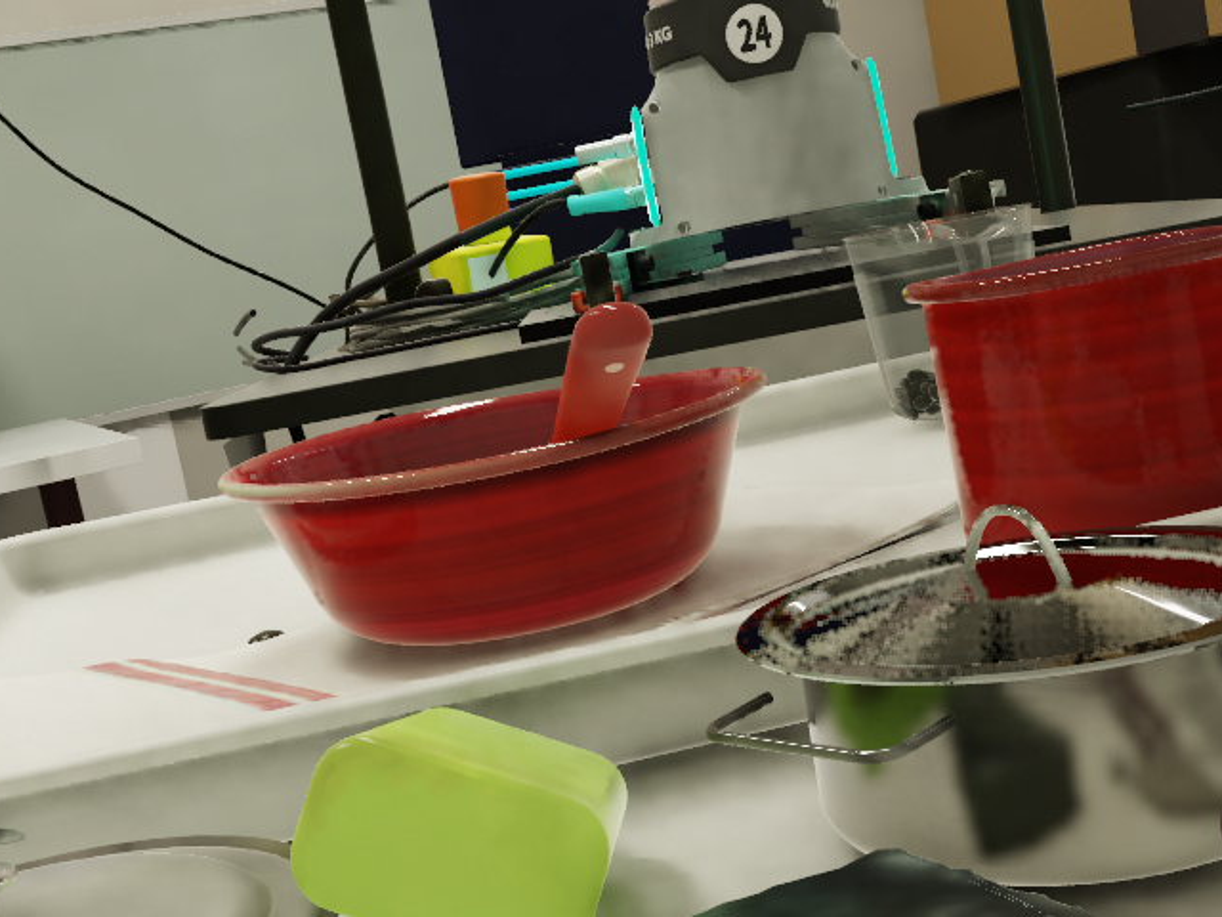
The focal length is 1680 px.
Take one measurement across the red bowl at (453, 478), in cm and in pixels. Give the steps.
Actual size: about 12.7 cm
Edges: (284, 554), (729, 479)
Apparent size = sqrt((729 - 284)^2 + (554 - 479)^2) = 451 px
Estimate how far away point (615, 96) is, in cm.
151.2
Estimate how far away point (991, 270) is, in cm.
45.6
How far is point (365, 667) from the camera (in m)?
0.468
